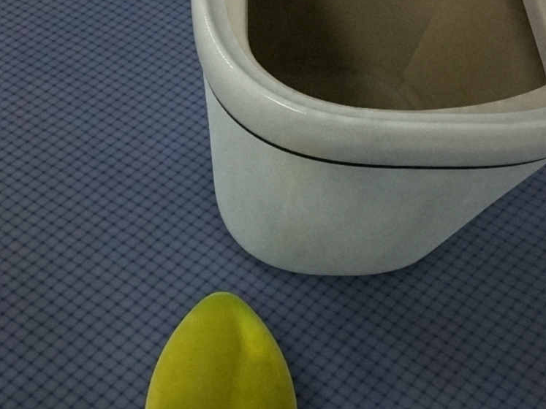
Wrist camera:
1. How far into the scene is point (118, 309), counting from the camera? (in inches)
Roughly 8.9 inches.
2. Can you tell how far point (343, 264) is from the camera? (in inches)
Roughly 8.6 inches.
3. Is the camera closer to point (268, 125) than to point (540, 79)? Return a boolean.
True
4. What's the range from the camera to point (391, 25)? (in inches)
Roughly 10.0 inches.
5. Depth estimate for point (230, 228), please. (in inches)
Roughly 9.1 inches.
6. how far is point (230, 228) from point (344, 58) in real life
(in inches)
Roughly 4.6 inches.
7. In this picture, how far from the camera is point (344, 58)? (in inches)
Roughly 10.9 inches.
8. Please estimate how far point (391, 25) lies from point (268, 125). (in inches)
Roughly 6.2 inches.
